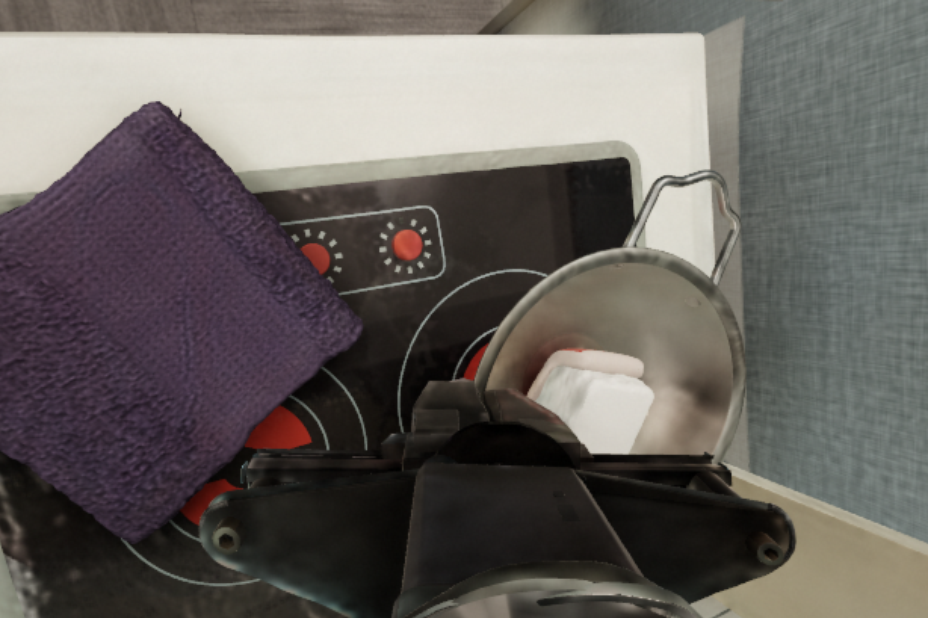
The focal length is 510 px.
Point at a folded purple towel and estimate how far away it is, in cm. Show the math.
Pixel: (97, 327)
Edges: (6, 211), (226, 464)
Apparent size = √((226 - 6)² + (464 - 211)²) = 335 px
Actual size ≈ 9.5 cm
Depth = focal length · actual size / apparent size = 510 · 9.5 / 335 = 14.5 cm
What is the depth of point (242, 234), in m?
0.159
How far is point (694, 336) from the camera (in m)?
0.172
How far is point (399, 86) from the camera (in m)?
0.197
